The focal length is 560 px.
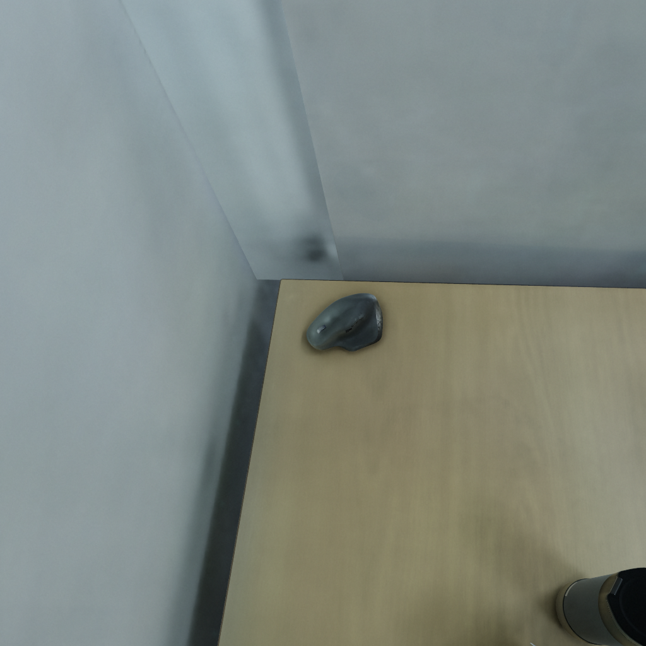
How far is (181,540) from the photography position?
78.2cm

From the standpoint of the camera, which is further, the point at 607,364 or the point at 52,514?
the point at 607,364

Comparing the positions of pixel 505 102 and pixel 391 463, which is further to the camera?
pixel 391 463

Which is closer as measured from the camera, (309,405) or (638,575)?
(638,575)

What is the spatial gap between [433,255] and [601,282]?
10.46 inches

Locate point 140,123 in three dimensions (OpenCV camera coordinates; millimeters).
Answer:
(-207, -226, 638)

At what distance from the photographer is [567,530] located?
0.688 metres

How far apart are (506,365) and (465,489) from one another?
186 millimetres

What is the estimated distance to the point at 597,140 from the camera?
0.628 metres

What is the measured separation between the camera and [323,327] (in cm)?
82.1

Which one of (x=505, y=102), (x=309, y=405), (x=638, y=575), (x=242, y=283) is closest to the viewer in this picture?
(x=638, y=575)

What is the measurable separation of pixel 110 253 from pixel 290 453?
36.8cm

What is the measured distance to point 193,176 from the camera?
0.781 meters

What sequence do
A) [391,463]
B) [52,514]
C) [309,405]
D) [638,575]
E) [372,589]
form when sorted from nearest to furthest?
[638,575] < [52,514] < [372,589] < [391,463] < [309,405]

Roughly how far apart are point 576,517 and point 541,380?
0.595 ft

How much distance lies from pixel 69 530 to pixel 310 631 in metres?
0.322

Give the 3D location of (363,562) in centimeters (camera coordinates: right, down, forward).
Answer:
(5.0, 30.1, 70.6)

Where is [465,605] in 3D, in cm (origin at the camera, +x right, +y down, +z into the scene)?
(17.0, 33.7, 66.7)

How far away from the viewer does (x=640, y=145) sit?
24.65 inches

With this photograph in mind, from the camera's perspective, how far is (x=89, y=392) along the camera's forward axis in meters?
0.558

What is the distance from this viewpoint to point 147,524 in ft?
2.248

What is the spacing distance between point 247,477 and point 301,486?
0.077m

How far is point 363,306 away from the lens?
2.707 ft
